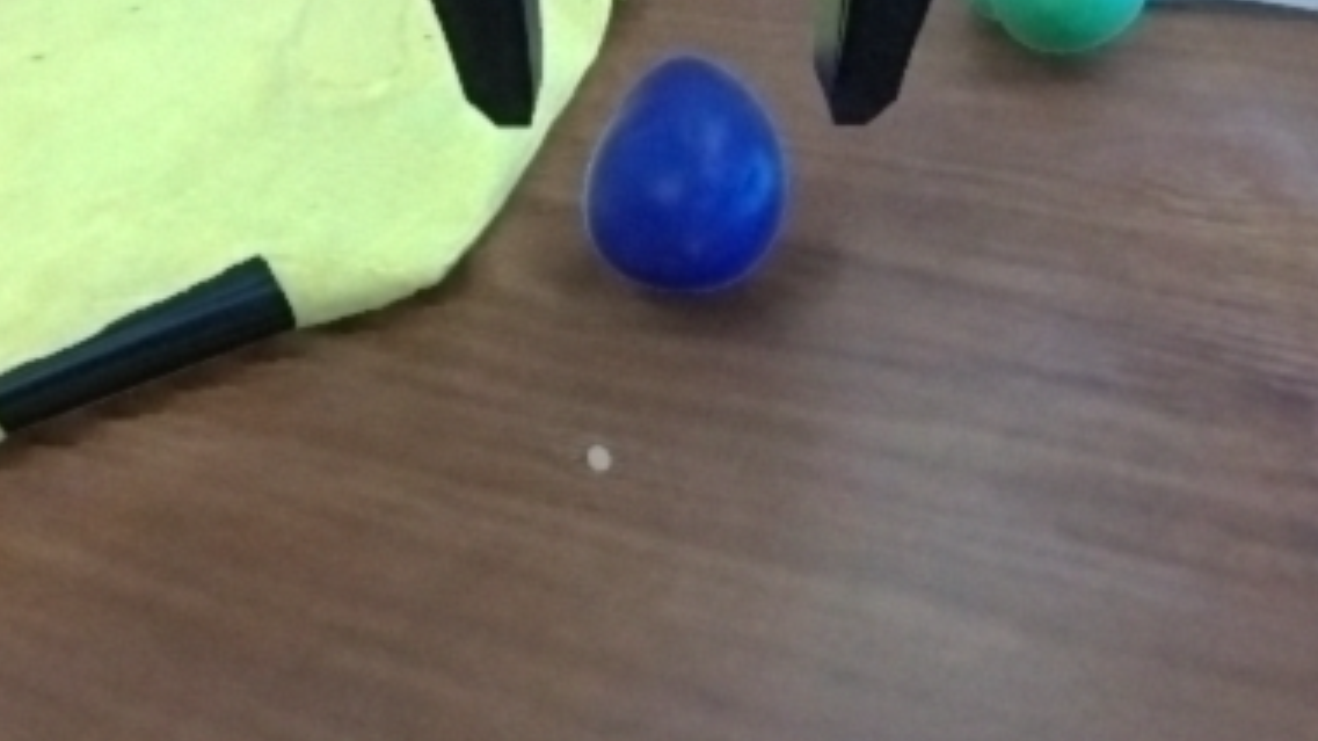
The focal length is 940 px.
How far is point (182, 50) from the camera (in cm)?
27.5
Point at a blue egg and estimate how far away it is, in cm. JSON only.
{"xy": [697, 196], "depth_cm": 16.3}
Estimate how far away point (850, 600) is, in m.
0.135
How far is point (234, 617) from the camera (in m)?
0.133
